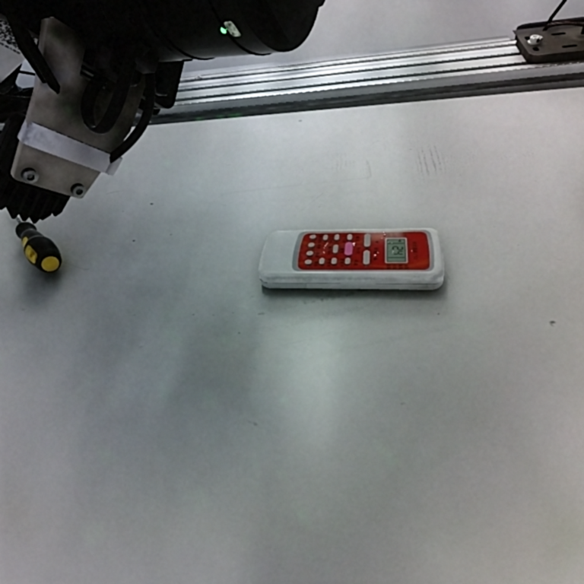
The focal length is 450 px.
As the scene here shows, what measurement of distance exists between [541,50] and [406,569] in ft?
1.84

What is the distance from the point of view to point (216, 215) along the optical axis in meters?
0.42

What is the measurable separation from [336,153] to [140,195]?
208 millimetres

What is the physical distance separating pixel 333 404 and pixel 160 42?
8.17 inches

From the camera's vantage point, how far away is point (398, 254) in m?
0.33

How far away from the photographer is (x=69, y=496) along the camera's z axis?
0.837 ft

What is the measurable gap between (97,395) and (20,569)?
0.10 m

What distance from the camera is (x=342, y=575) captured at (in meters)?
0.21

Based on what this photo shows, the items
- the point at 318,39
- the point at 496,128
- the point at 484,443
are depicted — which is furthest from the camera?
the point at 318,39

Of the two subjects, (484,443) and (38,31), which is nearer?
(38,31)

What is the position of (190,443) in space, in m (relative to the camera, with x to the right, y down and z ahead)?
(-0.060, 0.090, 0.267)

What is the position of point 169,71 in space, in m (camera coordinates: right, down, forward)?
(-0.069, -0.123, 0.251)

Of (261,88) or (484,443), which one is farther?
(261,88)

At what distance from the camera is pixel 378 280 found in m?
0.32

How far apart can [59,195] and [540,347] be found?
0.29m

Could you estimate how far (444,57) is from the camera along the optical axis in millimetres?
565

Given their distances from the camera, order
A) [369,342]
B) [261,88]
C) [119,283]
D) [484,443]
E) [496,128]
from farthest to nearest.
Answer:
[261,88] > [496,128] > [119,283] > [369,342] > [484,443]

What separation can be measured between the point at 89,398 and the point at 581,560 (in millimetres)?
288

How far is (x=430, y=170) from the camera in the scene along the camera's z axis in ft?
1.39

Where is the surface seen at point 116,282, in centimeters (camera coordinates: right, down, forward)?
(-14.7, -0.8, 37.6)

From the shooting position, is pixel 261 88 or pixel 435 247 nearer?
pixel 435 247

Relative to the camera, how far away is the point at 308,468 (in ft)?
0.81

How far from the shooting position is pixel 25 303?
37.4cm
